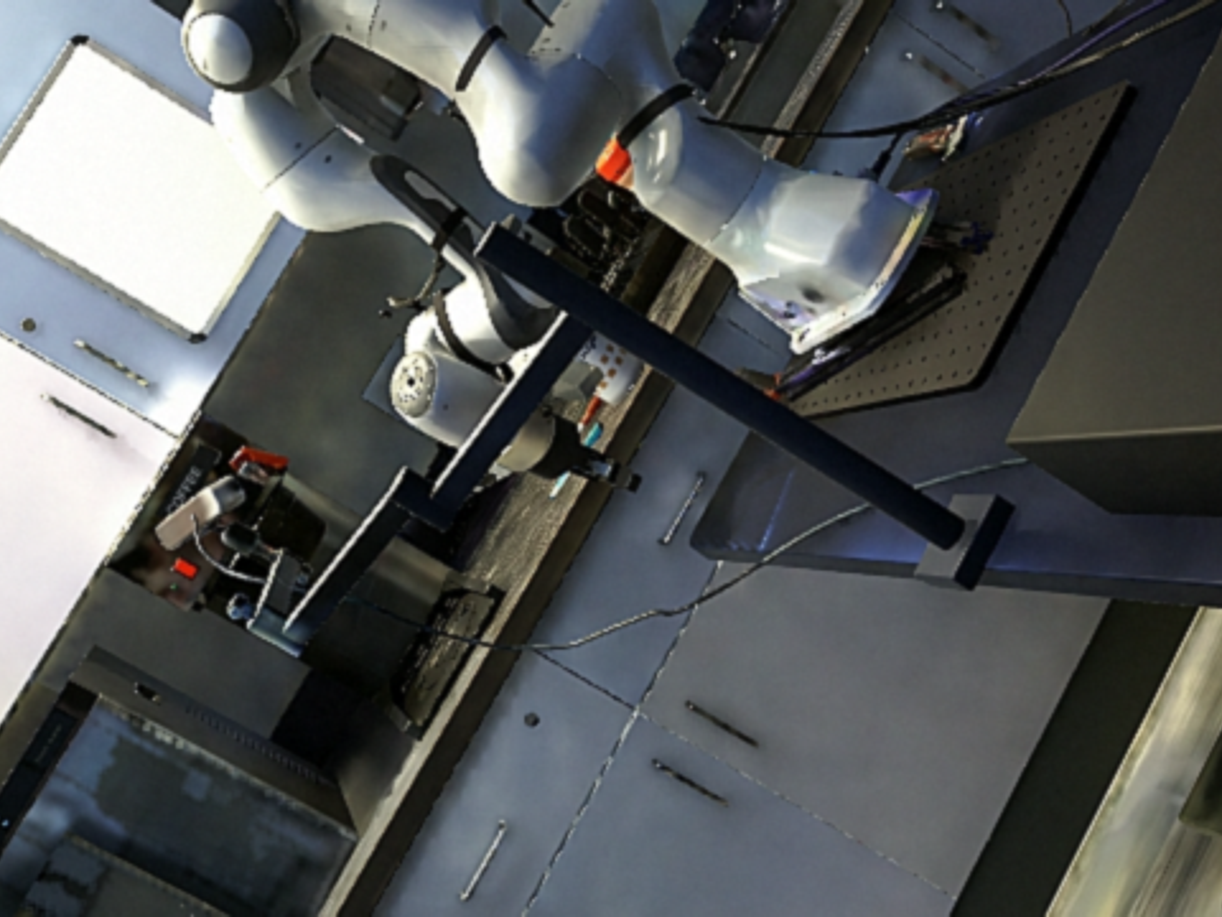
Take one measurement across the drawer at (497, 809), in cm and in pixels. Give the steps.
True size ≈ 16.4 cm
Endpoints: (448, 781), (559, 845)
Apparent size = √((559 - 448)² + (845 - 781)²) = 128 px
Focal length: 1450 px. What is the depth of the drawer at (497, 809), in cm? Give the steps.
Distance from the camera = focal length × true size / apparent size = 1450 × 16.4 / 128 = 185.8 cm
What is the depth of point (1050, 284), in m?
1.177
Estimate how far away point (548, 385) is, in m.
1.017
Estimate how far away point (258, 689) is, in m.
2.326
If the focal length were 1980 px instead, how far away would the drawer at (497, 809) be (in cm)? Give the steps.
Distance from the camera = focal length × true size / apparent size = 1980 × 16.4 / 128 = 253.7 cm
